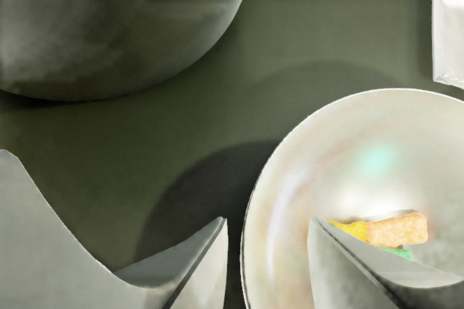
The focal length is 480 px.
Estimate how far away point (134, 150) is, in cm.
21.3
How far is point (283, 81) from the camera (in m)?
0.235
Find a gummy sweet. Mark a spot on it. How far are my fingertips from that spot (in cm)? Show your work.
Where the fingertips would meet: pixel (268, 228), depth ≈ 13.8 cm
Gummy sweet: pixel (411, 232), depth ≈ 20.5 cm
Forward = object depth - fingertip depth = 20.5 - 13.8 = 6.7 cm
Right of the fingertips ≈ 6.4 cm
Down from the fingertips ≈ 1.2 cm
Straight-line distance = sqrt(forward^2 + right^2 + down^2) = sqrt(6.7^2 + 6.4^2 + 1.2^2) = 9.3 cm
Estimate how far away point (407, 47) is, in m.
0.253
